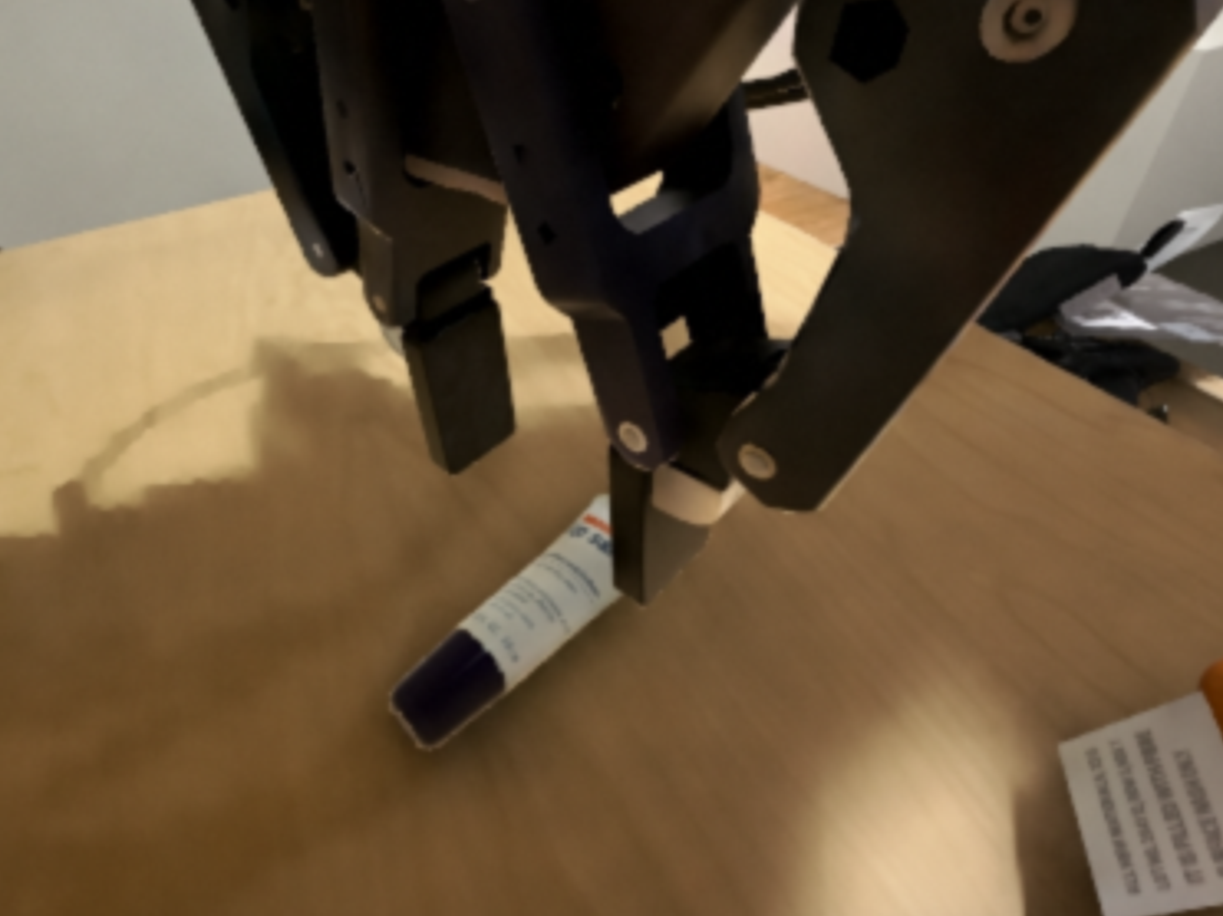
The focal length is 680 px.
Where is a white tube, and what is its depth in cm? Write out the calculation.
Location: (535, 604)
Edge pixels: (531, 565), (586, 624)
Size in pixels = √((586 - 531)² + (624 - 565)²) = 81 px
Physical size ≈ 2.0 cm
Distance from the camera = focal length · physical size / size in pixels = 680 · 2.0 / 81 = 16.8 cm
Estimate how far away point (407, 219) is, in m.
0.11
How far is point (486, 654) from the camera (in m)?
0.15
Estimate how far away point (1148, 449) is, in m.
0.20
